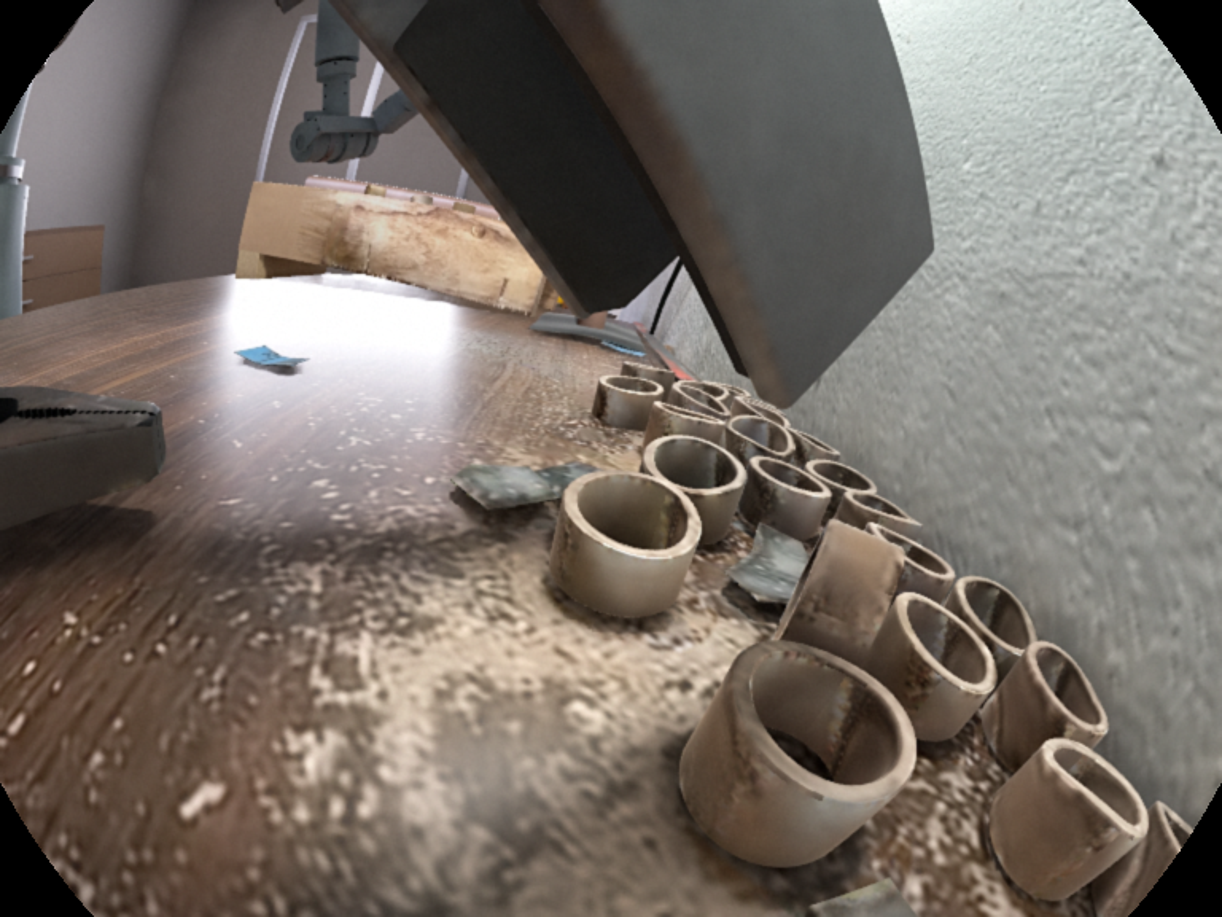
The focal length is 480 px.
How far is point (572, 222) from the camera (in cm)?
6.3
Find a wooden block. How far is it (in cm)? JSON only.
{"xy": [341, 218], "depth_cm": 32.0}
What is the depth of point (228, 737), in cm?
2.9
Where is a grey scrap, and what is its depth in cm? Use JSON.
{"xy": [782, 567], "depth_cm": 8.1}
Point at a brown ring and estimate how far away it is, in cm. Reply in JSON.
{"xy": [635, 521], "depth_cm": 7.7}
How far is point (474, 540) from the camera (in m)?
0.07
